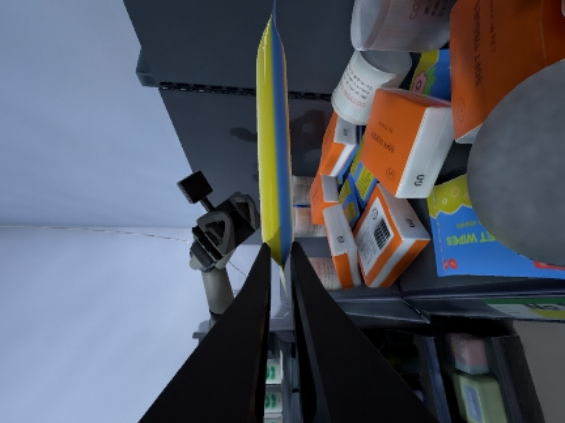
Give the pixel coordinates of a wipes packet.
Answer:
(275, 166)

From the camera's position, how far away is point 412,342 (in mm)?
1200

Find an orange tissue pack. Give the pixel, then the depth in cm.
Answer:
(344,264), 38.3 cm

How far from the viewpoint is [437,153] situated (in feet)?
0.768

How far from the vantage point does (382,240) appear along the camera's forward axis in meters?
0.307

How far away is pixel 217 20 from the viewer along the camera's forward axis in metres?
0.295

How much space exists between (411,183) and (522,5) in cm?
13.8

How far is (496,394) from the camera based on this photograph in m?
1.066

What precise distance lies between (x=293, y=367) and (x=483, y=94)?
45.62 inches

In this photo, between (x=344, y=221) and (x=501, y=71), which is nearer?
(x=501, y=71)

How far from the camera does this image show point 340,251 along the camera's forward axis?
0.366m

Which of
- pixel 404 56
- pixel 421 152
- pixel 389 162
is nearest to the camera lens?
pixel 421 152

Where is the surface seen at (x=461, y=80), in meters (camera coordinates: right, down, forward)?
(0.131, -0.097, 0.193)

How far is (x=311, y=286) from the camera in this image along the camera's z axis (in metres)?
0.080

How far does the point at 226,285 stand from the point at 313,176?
13.63 inches

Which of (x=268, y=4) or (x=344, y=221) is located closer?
(x=268, y=4)

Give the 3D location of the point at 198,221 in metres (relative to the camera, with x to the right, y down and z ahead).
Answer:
(-0.123, 0.013, 0.372)

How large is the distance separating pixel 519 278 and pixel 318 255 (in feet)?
1.718

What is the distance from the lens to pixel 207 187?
425mm
